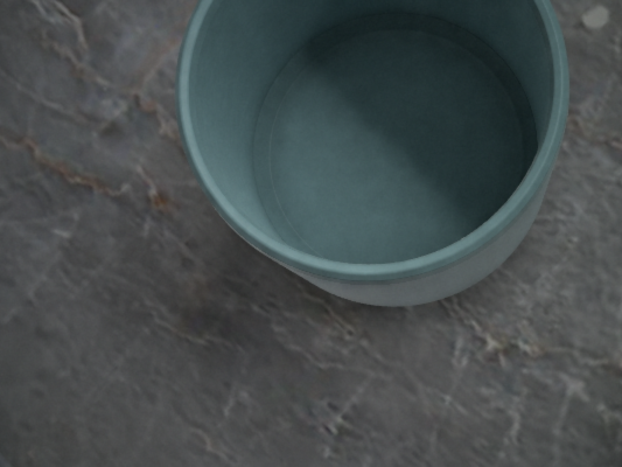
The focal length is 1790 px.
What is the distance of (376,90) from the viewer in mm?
396

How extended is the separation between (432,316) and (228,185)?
0.07 metres

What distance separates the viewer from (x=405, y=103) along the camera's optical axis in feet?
1.30

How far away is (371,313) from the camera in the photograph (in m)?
0.39

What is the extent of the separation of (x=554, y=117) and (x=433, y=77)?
0.08 m

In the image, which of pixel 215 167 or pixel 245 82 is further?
pixel 245 82

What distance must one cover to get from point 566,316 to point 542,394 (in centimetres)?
1.8

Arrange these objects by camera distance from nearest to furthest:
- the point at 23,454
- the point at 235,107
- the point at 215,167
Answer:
the point at 215,167 → the point at 235,107 → the point at 23,454

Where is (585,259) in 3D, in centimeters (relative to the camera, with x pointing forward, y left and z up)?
(39.0, -6.0, -0.6)

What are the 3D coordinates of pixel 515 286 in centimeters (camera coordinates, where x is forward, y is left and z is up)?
(39.1, -4.5, -1.2)

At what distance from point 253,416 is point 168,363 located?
0.02m

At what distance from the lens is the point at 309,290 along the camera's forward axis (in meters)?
0.40

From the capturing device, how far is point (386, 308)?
1.290 ft

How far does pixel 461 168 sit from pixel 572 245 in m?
0.03

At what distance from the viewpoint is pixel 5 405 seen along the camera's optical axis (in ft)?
1.31

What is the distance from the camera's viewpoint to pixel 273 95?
1.303 feet

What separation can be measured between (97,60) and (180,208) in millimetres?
40

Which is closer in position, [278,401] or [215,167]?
[215,167]

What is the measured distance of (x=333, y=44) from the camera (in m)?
0.40

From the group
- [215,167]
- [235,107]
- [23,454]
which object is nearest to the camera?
[215,167]

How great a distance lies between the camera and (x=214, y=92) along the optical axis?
1.154 ft

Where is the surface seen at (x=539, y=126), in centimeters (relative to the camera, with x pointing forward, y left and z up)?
(37.4, -4.8, 2.2)
